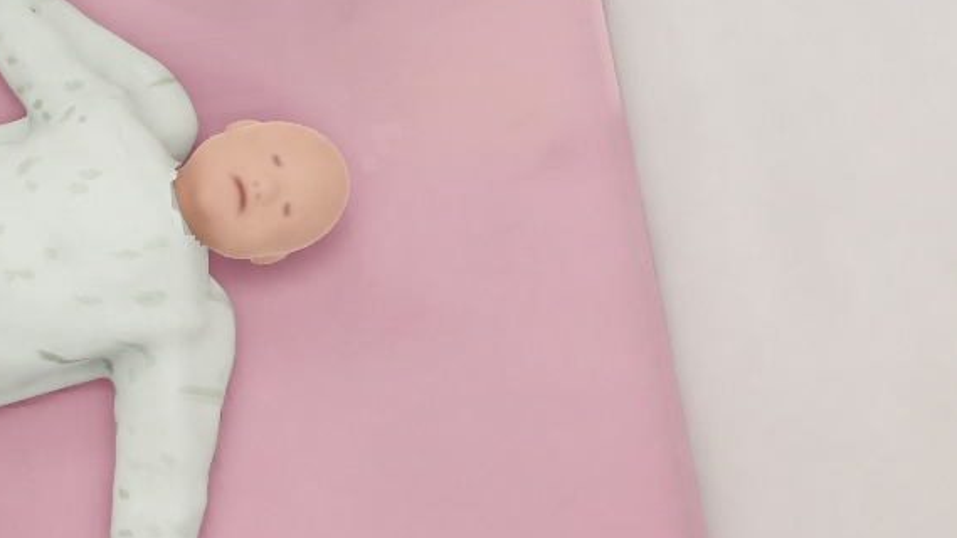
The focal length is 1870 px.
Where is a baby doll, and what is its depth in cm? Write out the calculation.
Position in the image: (231, 180)
Edge pixels: (228, 126), (291, 252)
Span in pixels = sqrt((291 - 228)^2 + (252 - 126)^2) = 141 px
Physical span: about 10.5 cm
Depth = focal length * physical span / span in pixels = 1870 * 10.5 / 141 = 139.3 cm
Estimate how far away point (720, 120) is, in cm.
139.8
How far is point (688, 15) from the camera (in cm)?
141.9
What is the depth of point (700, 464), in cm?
151.5
